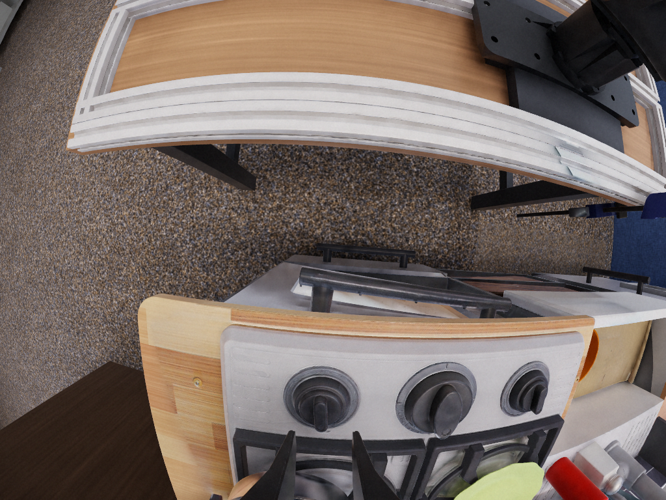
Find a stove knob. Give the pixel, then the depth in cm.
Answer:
[330, 396], 15.4 cm

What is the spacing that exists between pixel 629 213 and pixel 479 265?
2.084 ft

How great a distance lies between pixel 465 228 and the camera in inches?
27.86

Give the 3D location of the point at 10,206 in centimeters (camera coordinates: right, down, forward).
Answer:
(-140.6, -18.8, 68.0)

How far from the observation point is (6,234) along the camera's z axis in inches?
27.03

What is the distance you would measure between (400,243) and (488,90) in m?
0.549

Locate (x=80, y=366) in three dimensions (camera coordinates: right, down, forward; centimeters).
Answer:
(-93.2, 42.9, 72.3)

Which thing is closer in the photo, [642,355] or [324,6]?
[324,6]

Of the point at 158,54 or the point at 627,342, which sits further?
the point at 627,342

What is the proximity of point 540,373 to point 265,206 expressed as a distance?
2.150ft

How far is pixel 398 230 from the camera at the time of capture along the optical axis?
2.316ft

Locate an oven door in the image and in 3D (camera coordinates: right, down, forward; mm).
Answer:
(323,264), at (-17, 27, 529)

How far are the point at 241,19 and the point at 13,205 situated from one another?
1389mm

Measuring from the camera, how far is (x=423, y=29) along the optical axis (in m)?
0.168

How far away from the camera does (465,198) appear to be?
2.305ft

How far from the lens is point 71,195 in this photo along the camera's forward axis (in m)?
0.686

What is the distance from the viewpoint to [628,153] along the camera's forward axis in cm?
17.5

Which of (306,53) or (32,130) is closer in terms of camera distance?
(306,53)

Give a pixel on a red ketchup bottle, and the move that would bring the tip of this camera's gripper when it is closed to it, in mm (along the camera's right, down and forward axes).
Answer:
[564, 482], offset (247, 150, 40)

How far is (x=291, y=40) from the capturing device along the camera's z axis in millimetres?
168
